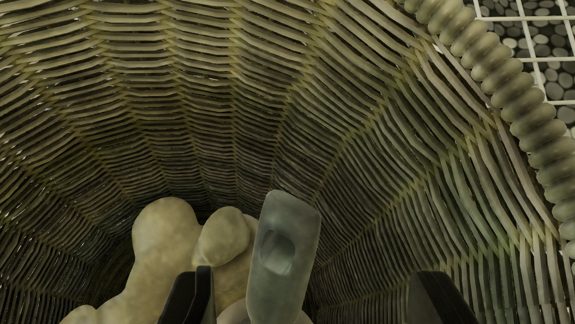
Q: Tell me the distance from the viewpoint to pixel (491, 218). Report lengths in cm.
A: Around 15.6 cm.
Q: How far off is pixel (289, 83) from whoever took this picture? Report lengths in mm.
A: 218 mm or so.
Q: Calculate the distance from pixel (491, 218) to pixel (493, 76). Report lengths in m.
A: Estimated: 0.048 m.
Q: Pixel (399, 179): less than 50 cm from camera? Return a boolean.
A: True
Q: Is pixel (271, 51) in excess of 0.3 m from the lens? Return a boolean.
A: False
